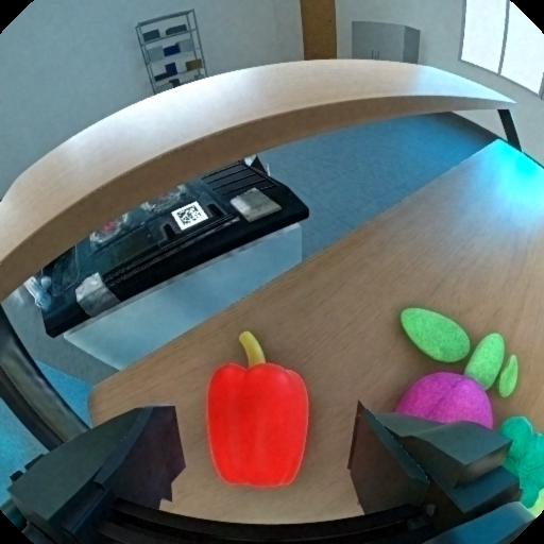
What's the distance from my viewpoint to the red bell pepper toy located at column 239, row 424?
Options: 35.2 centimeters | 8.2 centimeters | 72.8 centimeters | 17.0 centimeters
8.2 centimeters
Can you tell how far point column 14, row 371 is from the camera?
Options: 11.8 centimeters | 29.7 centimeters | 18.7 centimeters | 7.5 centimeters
7.5 centimeters
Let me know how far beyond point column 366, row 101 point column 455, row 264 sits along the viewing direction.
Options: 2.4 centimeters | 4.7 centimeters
4.7 centimeters
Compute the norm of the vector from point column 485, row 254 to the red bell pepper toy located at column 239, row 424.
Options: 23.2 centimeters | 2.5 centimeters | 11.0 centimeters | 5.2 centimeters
23.2 centimeters
